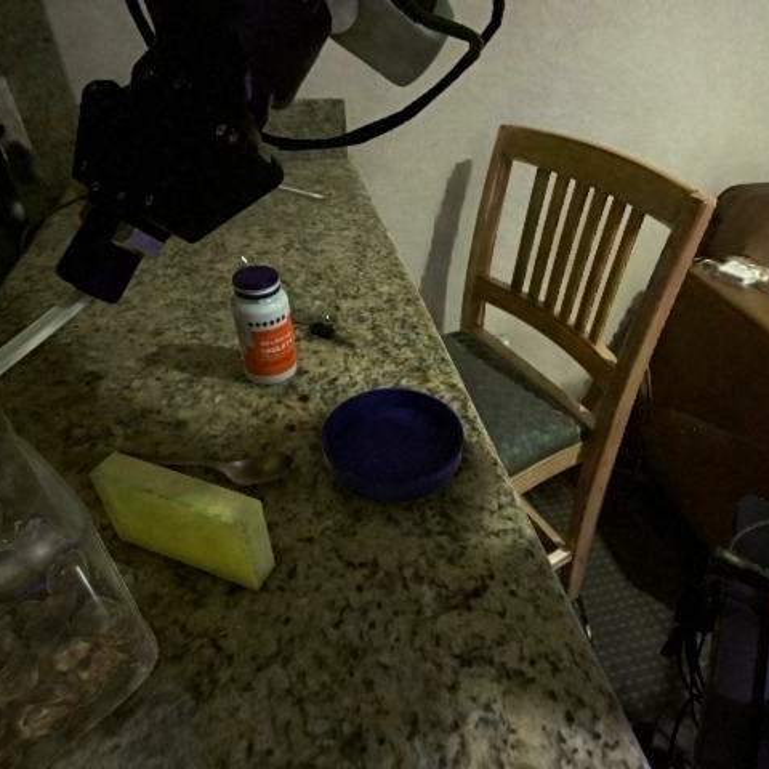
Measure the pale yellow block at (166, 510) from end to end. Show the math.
Actual size ≈ 12.4 cm
Opposite edges: (93, 483), (271, 550)
Apparent size = √((271 - 93)² + (550 - 483)²) = 190 px
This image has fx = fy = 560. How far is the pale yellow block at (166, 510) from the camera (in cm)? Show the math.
Depth = focal length · actual size / apparent size = 560 · 12.4 / 190 = 36.5 cm
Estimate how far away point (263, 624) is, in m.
0.353
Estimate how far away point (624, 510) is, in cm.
166.4
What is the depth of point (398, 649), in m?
0.343
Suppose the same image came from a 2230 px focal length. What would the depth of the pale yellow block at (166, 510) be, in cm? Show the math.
Depth = focal length · actual size / apparent size = 2230 · 12.4 / 190 = 145.5 cm
